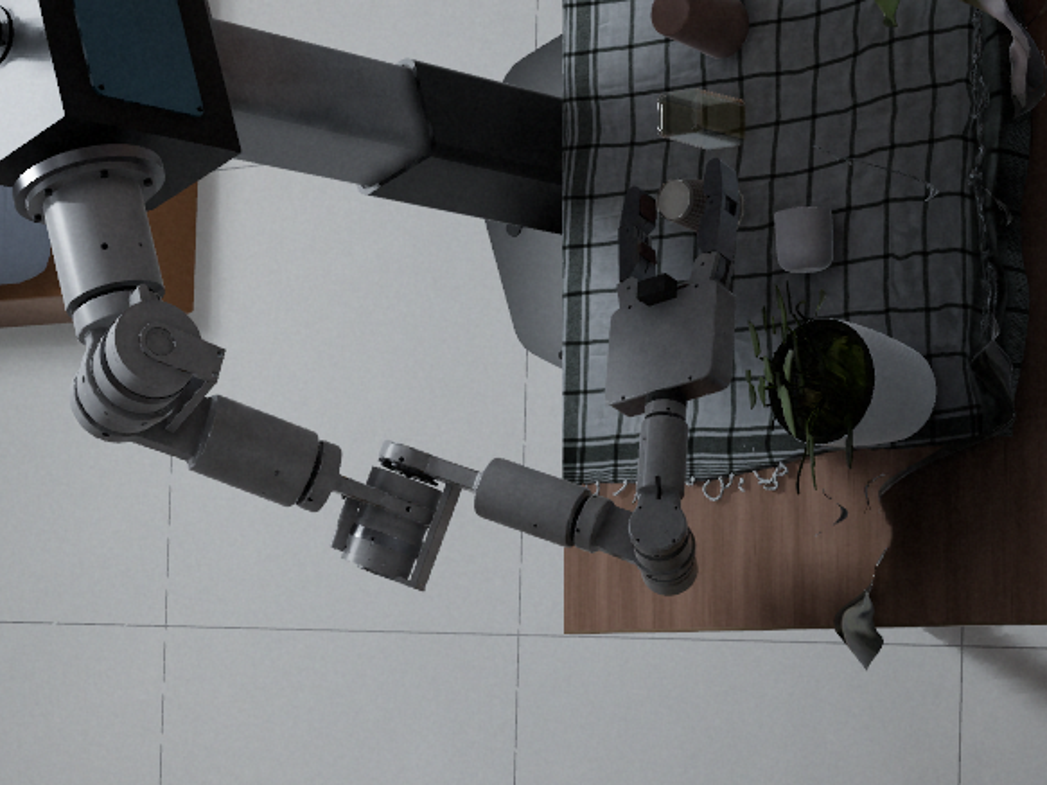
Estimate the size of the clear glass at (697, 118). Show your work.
Physical span: about 11.1 cm
Edges: (657, 118), (745, 118)
Span in the image = 745 - 657 = 88 px
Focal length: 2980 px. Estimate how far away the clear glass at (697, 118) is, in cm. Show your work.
Distance from the camera = focal length * physical span / span in the image = 2980 * 11.1 / 88 = 375.9 cm
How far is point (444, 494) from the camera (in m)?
3.463
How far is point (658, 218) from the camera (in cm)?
364.5
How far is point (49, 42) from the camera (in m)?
3.328
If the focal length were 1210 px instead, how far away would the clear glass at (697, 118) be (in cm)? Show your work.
Distance from the camera = focal length * physical span / span in the image = 1210 * 11.1 / 88 = 152.6 cm
